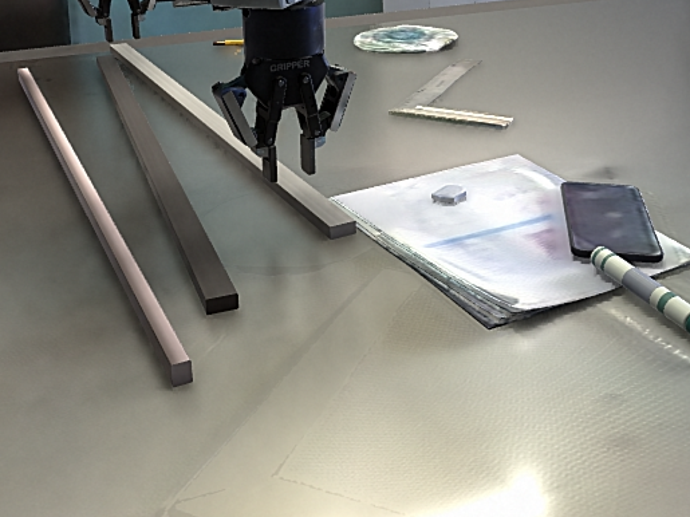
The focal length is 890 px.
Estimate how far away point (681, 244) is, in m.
0.813
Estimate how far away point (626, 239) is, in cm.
79.1
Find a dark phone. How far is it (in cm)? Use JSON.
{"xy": [606, 204], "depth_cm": 86.5}
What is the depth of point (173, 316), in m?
0.693
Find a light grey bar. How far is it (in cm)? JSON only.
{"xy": [342, 224], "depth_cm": 82.0}
